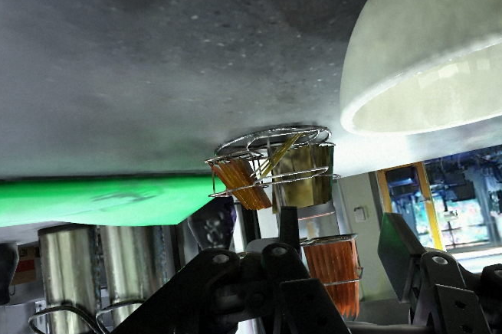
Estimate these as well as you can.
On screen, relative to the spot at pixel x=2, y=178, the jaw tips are lower.
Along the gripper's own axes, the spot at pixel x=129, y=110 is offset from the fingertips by 14 centimeters left, 3 centimeters up and 13 centimeters forward.
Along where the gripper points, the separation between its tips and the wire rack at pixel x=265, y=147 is 26 centimeters.
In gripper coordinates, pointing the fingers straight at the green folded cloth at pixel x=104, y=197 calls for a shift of 26 centimeters left and 11 centimeters down.
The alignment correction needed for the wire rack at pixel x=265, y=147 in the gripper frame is 5 centimeters left and 3 centimeters down.
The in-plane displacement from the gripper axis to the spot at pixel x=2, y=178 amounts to 33 centimeters left and 6 centimeters down.
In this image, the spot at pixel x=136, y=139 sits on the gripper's left.
